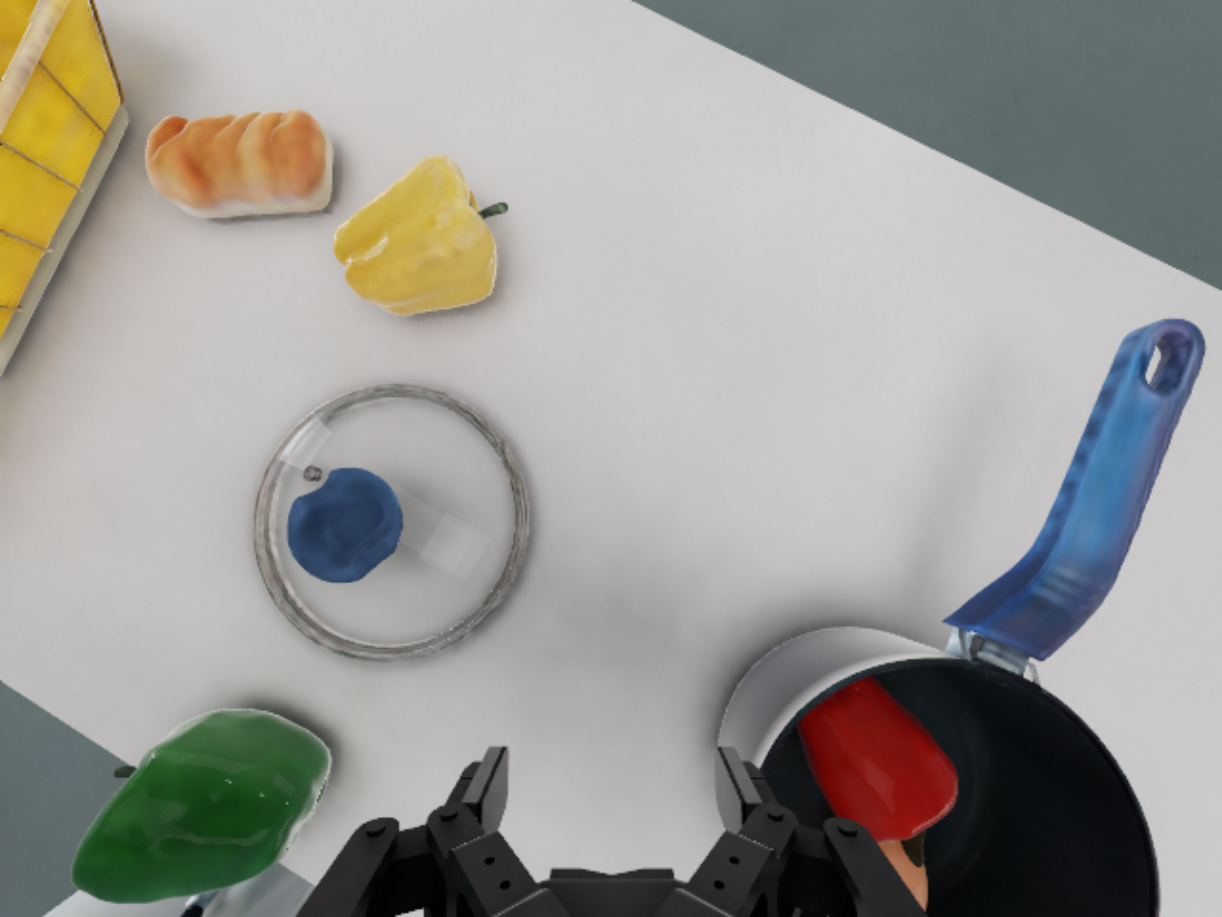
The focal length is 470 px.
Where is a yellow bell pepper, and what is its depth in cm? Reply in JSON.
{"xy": [421, 224], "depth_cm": 25.0}
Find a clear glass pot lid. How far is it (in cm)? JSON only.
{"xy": [358, 524], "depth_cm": 25.4}
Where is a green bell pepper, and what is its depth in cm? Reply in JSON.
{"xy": [189, 822], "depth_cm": 22.1}
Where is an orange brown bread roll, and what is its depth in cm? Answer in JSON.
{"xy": [243, 169], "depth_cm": 28.8}
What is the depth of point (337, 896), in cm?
10.8
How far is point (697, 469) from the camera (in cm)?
29.9
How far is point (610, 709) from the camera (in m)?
0.285
